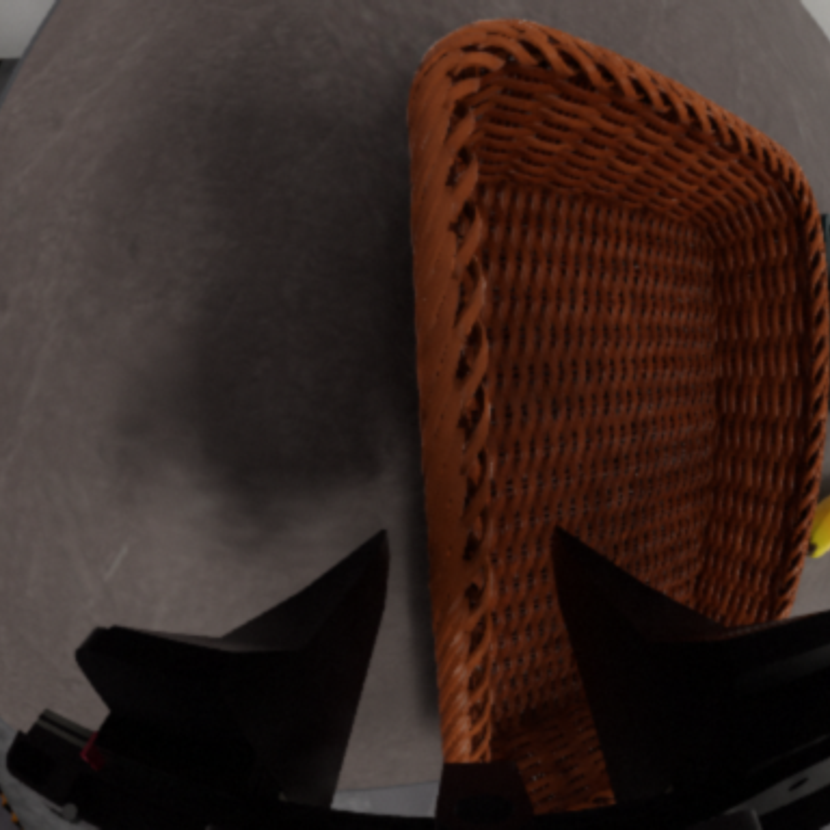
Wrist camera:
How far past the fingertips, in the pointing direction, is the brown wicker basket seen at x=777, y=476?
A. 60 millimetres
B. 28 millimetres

A

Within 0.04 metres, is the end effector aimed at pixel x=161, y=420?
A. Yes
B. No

B

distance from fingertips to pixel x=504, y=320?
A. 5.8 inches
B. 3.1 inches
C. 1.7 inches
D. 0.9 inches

B

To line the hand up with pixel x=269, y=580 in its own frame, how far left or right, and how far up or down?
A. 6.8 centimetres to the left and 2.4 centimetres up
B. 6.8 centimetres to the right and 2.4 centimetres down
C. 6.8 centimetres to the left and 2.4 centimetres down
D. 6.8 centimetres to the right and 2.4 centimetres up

C

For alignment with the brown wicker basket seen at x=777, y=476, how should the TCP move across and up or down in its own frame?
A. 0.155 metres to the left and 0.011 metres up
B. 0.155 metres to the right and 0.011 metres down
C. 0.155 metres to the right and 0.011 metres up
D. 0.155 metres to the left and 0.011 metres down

B

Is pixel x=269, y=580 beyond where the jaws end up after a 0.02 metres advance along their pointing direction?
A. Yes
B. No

B

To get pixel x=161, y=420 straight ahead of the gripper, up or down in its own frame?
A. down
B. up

B

